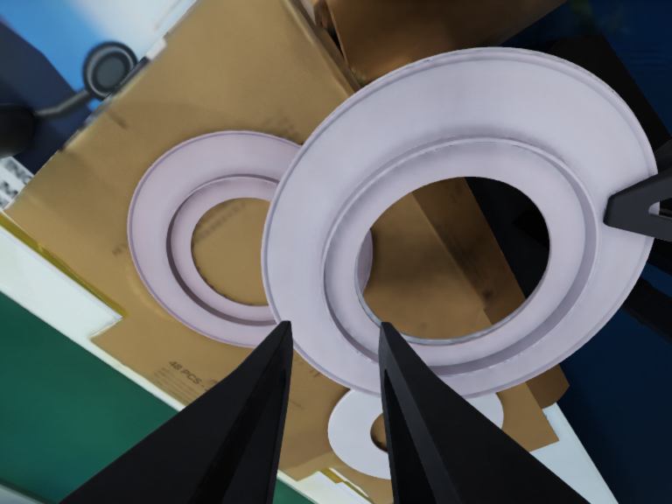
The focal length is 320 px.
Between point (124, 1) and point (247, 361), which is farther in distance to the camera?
point (124, 1)

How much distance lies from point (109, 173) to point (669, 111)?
4.674 feet

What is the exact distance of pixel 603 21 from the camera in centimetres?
85.0

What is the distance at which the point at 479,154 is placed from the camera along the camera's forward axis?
0.139 meters

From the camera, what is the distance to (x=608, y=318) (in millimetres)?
178

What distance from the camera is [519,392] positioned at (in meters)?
0.348

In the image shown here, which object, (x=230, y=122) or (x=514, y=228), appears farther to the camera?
(x=514, y=228)

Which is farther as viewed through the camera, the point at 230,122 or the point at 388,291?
the point at 388,291

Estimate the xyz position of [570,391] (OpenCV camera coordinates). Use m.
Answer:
(1.117, 0.666, 1.513)

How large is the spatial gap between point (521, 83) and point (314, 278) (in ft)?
0.407

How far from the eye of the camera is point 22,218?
247mm

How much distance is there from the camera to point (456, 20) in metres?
0.234

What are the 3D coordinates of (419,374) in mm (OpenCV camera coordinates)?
(19, 28, 72)

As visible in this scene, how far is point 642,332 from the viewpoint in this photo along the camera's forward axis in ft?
4.434

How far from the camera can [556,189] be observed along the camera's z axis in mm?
146

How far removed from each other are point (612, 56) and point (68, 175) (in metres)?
0.962

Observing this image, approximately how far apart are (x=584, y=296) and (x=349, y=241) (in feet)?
0.438
